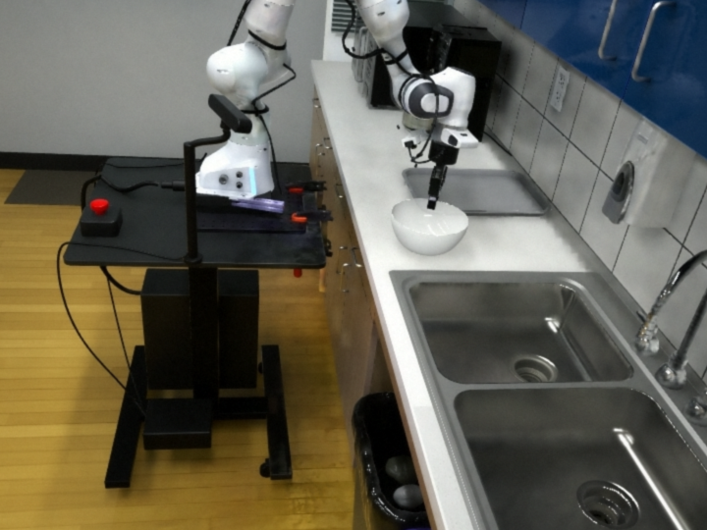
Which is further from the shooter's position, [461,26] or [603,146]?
[461,26]

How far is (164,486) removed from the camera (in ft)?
6.695

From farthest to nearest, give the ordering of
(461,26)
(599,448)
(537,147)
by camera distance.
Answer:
(461,26) → (537,147) → (599,448)

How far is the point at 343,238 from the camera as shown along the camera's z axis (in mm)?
2289

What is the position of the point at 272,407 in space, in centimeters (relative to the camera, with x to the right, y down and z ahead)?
(-27.4, 48.2, 225.2)

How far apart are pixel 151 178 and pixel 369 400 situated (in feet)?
3.006

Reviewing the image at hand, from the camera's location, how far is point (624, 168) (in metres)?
1.478

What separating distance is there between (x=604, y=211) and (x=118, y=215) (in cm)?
117.5

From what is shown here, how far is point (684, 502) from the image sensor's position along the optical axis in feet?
3.971

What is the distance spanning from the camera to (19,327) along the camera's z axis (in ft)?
8.566

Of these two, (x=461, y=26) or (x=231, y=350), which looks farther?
(x=461, y=26)

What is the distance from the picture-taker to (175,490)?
6.667 ft

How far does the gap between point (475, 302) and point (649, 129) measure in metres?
0.552

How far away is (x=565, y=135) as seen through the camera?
77.74 inches

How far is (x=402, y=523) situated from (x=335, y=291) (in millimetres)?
1159

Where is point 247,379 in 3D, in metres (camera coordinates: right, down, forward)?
(-0.358, 0.388, 2.259)

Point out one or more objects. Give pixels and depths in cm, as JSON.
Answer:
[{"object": "tap spout", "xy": [706, 298], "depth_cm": 124.6}, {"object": "grey dispenser panel", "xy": [618, 210], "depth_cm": 149.3}]

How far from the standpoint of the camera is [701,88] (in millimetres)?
842
